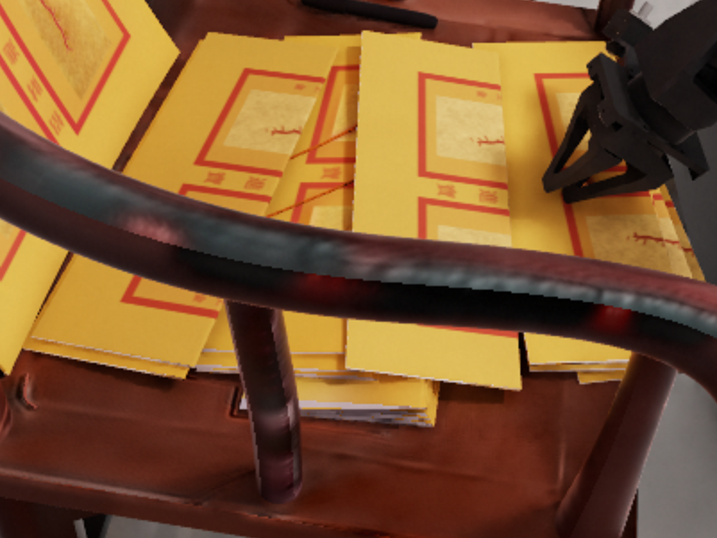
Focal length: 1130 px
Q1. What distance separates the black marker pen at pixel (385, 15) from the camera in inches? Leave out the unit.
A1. 39.6

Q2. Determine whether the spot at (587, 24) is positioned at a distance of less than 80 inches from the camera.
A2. Yes.

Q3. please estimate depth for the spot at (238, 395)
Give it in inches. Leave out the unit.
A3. 30.0

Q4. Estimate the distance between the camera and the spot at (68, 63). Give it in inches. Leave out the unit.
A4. 33.4

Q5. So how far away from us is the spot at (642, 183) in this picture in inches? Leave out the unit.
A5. 31.8

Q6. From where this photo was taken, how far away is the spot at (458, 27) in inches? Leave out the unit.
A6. 40.0

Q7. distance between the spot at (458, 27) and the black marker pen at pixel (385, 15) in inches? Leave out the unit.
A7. 2.7

